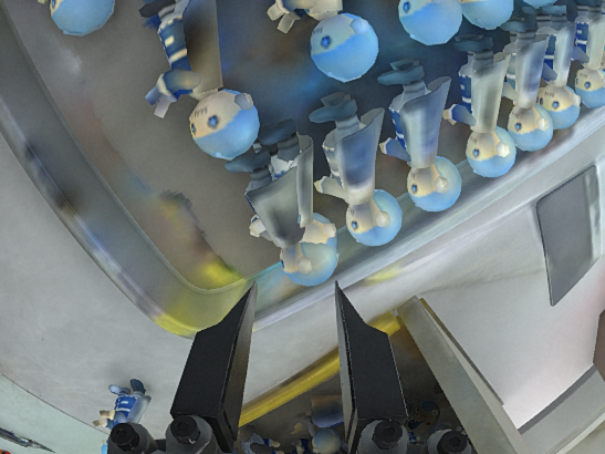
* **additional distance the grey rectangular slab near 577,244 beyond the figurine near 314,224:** 81 mm
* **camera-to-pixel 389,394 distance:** 66 mm
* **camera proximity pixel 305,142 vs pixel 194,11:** pixel 194,11
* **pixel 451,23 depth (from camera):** 91 mm
